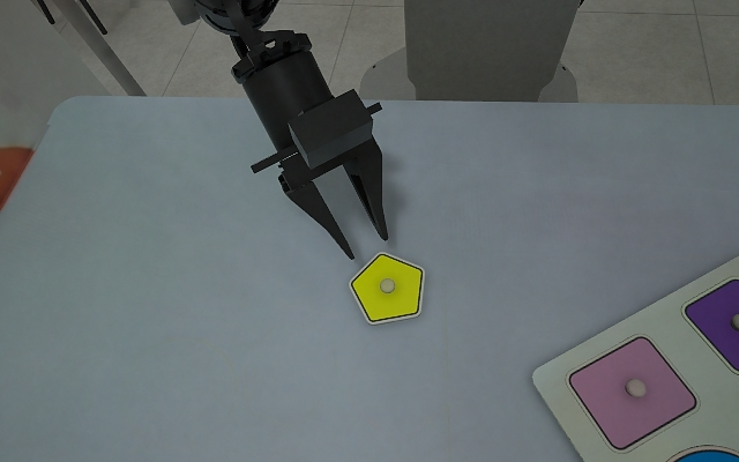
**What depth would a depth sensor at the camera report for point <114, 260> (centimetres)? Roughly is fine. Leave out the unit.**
43

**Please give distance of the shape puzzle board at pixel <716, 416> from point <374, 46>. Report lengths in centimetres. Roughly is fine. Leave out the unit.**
152

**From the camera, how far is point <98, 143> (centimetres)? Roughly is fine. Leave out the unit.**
51

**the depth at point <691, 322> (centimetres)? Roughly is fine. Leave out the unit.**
35

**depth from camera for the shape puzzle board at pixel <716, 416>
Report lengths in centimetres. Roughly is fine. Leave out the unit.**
32

